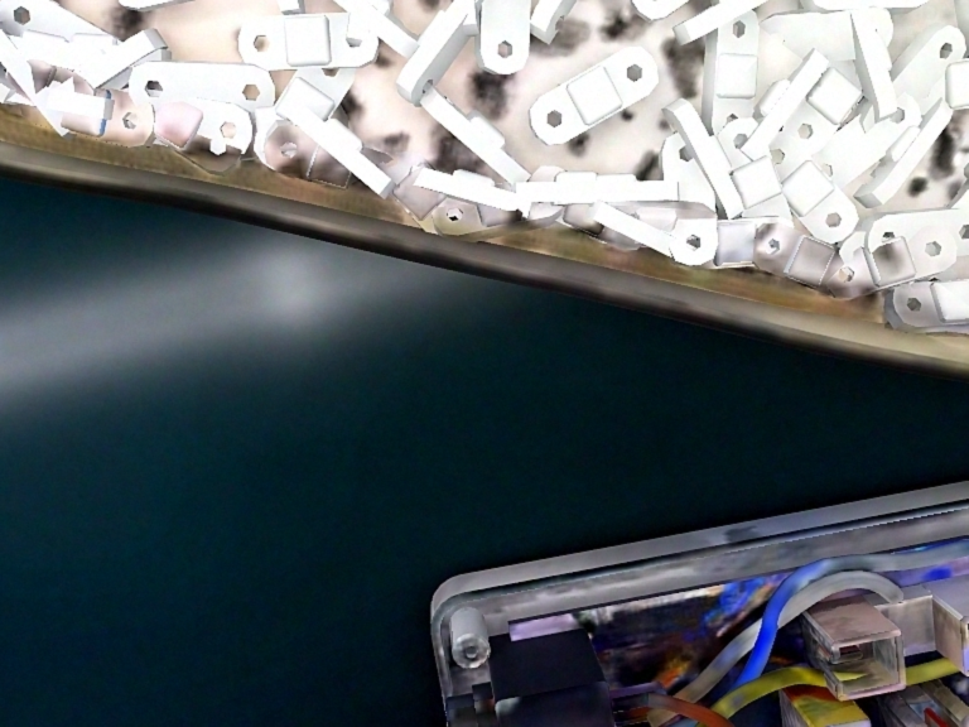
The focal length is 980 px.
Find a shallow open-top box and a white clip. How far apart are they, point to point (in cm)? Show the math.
Shallow open-top box: pixel (906, 348), depth ~ 15.1 cm
White clip: pixel (598, 99), depth ~ 14.8 cm
Gap in the image plane ~ 6.1 cm
Depth gap = 15.1 - 14.8 = 0.3 cm
Total distance = sqrt(gap in the image plane**2 + depth gap**2) = sqrt(6.1**2 + 0.3**2) = 6.1 cm
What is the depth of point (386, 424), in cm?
18.3
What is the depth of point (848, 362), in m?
0.187
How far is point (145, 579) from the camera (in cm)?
18.4
